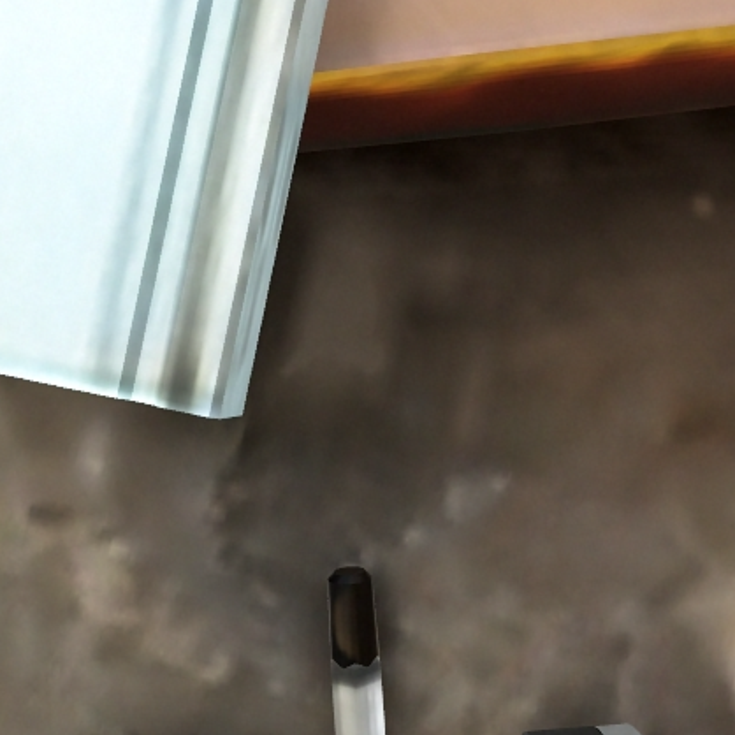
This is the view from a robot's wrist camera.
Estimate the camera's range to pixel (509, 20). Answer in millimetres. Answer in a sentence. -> Pixel (509, 20) is at a depth of 64 mm.
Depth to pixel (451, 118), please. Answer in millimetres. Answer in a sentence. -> Pixel (451, 118) sits 80 mm from the camera.
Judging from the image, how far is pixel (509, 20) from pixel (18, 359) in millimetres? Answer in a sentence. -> A straight line from pixel (509, 20) to pixel (18, 359) would be 62 mm long.
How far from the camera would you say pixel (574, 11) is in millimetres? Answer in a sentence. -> The distance from the camera to pixel (574, 11) is 64 mm.
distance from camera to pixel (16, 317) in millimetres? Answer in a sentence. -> The z-distance from the camera to pixel (16, 317) is 51 mm.
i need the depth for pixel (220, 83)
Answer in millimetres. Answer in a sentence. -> Pixel (220, 83) appears at a camera distance of 53 mm.
